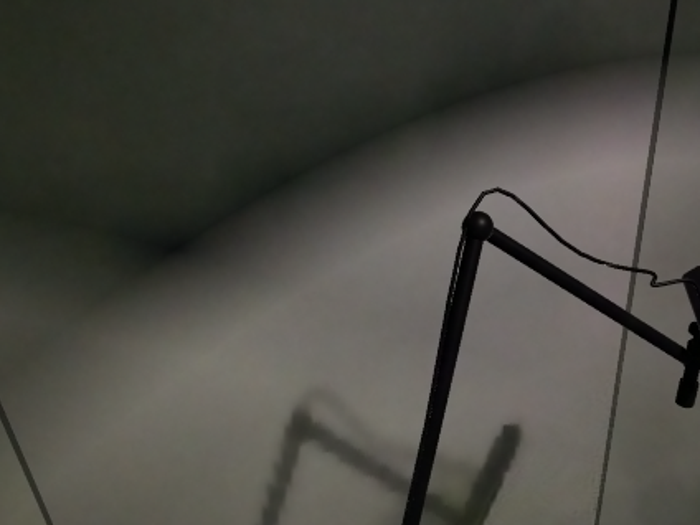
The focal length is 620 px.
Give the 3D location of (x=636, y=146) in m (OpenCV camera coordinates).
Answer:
(0.501, -0.204, 1.093)

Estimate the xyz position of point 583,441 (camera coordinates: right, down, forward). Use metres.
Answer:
(0.525, 0.404, 1.391)

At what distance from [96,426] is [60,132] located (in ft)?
1.815

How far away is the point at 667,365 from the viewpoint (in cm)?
133.6

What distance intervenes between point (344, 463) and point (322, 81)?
780 mm

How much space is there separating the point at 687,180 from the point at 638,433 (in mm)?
603

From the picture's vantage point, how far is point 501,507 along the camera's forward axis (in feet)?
4.715

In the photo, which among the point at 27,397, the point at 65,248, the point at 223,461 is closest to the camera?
the point at 65,248

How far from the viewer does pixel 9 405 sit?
1.085 metres

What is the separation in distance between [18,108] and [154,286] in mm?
339

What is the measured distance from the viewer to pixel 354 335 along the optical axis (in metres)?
1.156

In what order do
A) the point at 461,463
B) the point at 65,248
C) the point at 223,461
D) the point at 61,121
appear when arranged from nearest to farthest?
1. the point at 61,121
2. the point at 65,248
3. the point at 223,461
4. the point at 461,463

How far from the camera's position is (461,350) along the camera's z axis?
121.7 cm

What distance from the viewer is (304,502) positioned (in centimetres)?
131.8

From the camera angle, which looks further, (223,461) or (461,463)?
(461,463)

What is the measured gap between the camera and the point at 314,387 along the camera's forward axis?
119.0 centimetres

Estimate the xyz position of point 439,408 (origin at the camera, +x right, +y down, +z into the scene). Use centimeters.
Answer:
(9.1, 14.9, 62.6)

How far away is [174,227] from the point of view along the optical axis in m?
1.000

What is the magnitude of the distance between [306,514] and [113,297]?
651 mm

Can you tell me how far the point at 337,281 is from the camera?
1100 mm

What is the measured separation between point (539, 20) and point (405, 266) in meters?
0.452

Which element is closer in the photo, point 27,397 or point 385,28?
point 385,28

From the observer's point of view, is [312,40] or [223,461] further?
[223,461]
